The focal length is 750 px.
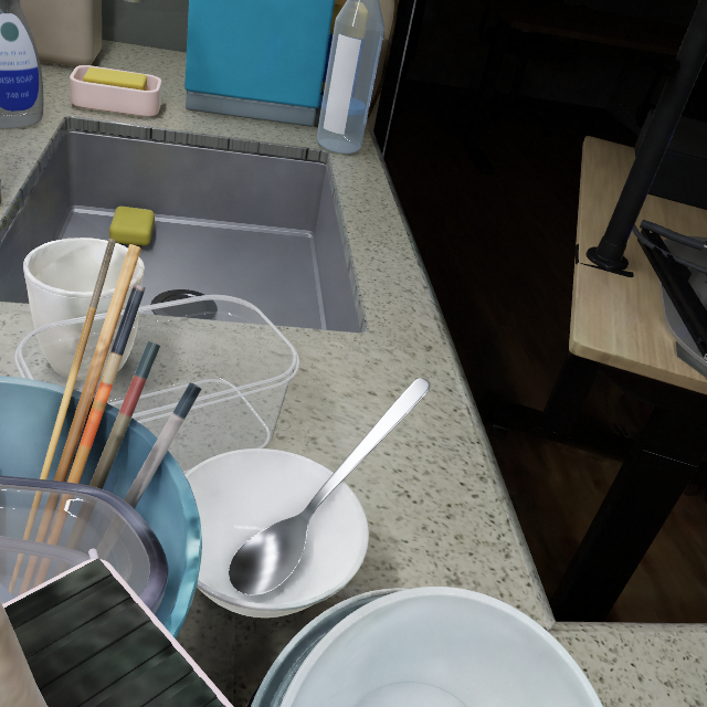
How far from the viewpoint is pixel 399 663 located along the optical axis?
0.36m

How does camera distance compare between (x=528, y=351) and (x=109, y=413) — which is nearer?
(x=109, y=413)

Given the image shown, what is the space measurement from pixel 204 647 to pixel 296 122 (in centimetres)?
98.5

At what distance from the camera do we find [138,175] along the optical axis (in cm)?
118.1

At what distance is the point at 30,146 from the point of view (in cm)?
100.3

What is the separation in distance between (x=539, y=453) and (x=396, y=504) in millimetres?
1541

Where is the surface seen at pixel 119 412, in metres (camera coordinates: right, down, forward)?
(-0.136, 0.034, 0.435)

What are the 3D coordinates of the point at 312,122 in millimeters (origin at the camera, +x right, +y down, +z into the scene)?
(-70, -390, 1262)

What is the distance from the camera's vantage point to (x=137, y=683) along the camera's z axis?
0.620ft

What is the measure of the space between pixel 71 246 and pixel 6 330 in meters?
0.11

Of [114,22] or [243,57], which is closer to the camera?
[243,57]

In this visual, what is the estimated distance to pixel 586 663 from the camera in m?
0.49

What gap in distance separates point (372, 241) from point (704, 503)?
148.1cm

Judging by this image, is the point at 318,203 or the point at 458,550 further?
the point at 318,203

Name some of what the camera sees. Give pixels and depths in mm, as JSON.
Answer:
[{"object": "tall clear bottle", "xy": [338, 136], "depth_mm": 1168}, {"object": "yellow sponge", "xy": [127, 230], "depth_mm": 1121}, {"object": "spoon", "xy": [271, 547], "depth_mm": 504}, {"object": "chopstick", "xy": [80, 464], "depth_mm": 435}]

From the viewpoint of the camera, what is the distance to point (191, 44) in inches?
45.94

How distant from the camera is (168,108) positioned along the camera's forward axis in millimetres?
1218

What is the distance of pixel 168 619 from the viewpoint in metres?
0.34
